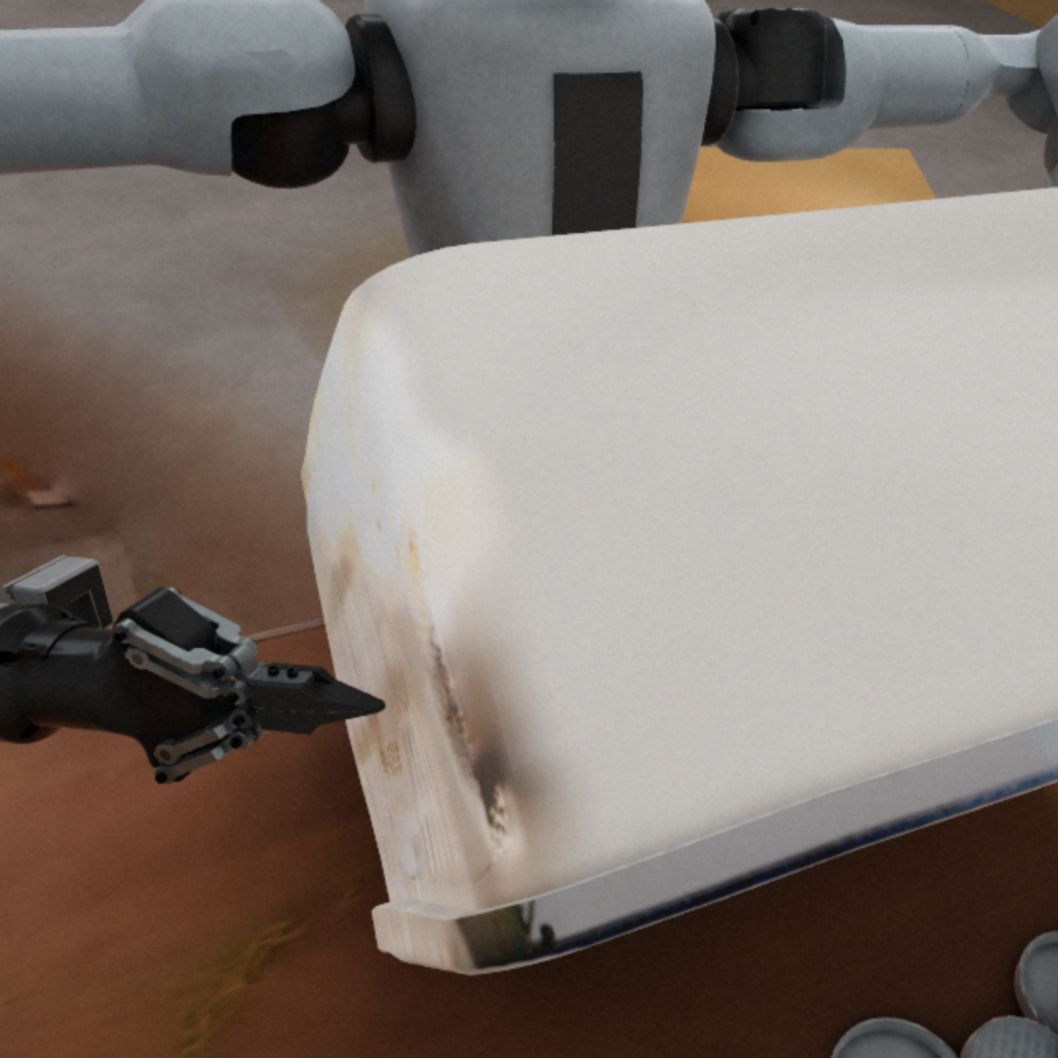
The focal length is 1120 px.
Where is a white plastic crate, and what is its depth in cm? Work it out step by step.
Pixel: (944, 574)
Endpoints: (695, 223), (909, 831)
Apparent size = √((909 − 695)² + (831 − 223)²) = 645 px
Physical size ≈ 29.4 cm
Distance = focal length × physical size ÷ apparent size = 1120 × 29.4 ÷ 645 = 51.1 cm
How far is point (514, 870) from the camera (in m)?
0.42
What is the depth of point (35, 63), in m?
0.71
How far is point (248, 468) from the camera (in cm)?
232.3
